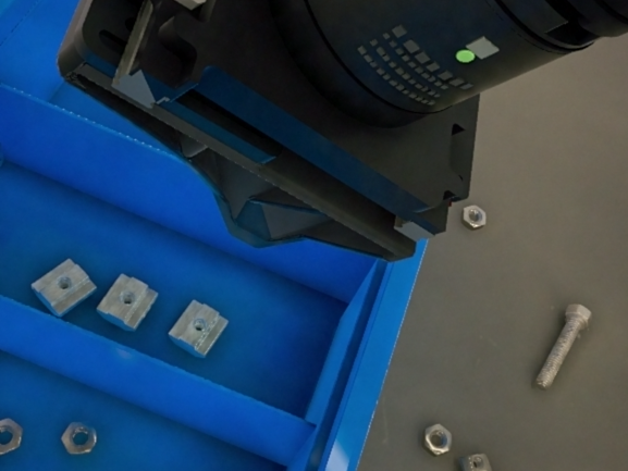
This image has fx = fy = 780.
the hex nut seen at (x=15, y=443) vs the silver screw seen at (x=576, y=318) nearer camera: The hex nut
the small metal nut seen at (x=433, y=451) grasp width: 13 mm
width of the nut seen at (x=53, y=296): 21 mm
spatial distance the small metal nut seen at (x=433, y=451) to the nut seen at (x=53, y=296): 179 mm
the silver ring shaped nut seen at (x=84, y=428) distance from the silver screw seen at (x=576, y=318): 239 mm
